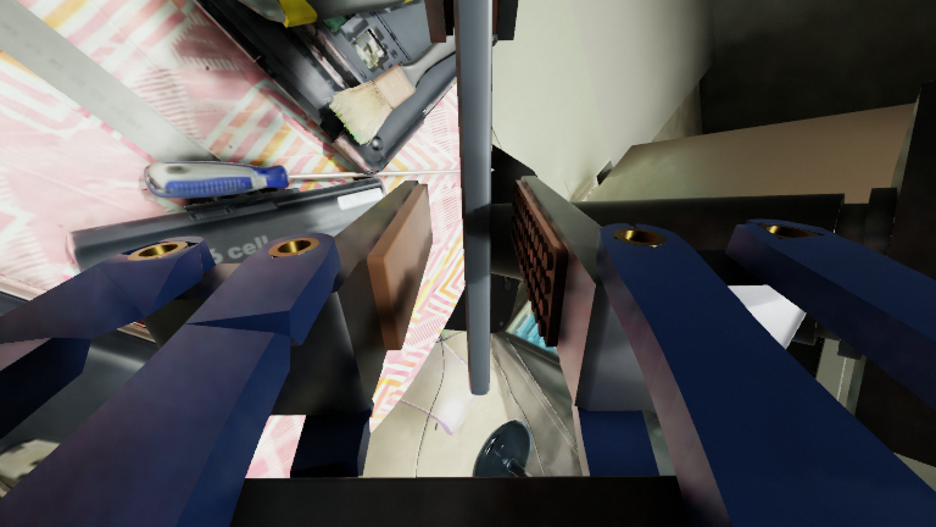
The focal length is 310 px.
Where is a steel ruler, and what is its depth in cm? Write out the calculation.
Location: (18, 32)
Opposite edges: (88, 111), (114, 77)
Span in the image = sqrt((114 - 88)**2 + (111 - 77)**2) = 43 px
True span ~ 2.6 cm
Depth = focal length * true span / span in the image = 310 * 2.6 / 43 = 18.7 cm
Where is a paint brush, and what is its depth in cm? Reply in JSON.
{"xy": [390, 87], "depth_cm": 26.2}
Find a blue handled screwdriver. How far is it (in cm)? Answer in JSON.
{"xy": [229, 182], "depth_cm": 21.9}
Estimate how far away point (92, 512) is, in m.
0.014
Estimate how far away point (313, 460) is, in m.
0.043
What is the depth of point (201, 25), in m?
0.217
